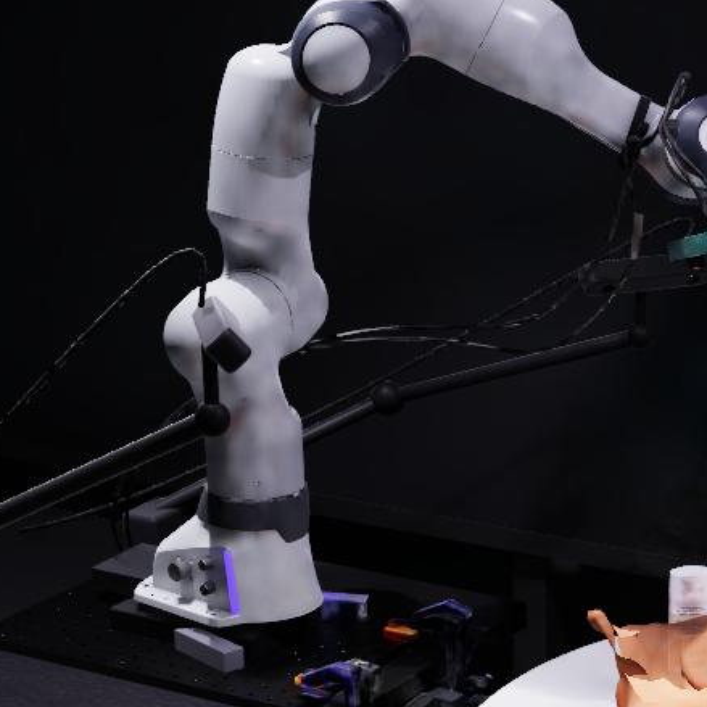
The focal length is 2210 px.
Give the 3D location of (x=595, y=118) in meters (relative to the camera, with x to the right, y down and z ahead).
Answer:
(0.259, -0.251, 2.410)

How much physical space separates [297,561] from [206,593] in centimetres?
10.9

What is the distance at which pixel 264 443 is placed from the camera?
244.7 centimetres

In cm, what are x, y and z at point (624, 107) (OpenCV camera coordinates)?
(29.1, -26.4, 241.5)

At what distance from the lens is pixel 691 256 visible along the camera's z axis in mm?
2323

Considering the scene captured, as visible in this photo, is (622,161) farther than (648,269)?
No

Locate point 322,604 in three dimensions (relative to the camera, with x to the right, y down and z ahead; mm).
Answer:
(-36, 296, 2596)

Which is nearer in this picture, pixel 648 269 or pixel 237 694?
pixel 237 694

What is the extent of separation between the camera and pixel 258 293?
7.900 ft

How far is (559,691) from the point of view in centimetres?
237.2

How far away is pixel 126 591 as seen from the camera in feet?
8.700

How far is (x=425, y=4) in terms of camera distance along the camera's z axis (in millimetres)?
2295

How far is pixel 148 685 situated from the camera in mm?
2441

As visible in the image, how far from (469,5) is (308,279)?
1.194 feet

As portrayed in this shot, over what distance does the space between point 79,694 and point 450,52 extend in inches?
31.58

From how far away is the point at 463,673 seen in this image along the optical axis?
8.302 ft

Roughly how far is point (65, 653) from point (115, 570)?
0.579 feet

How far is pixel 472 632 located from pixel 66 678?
18.90 inches

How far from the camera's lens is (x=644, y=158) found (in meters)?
2.421

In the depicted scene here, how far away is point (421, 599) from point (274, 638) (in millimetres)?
257
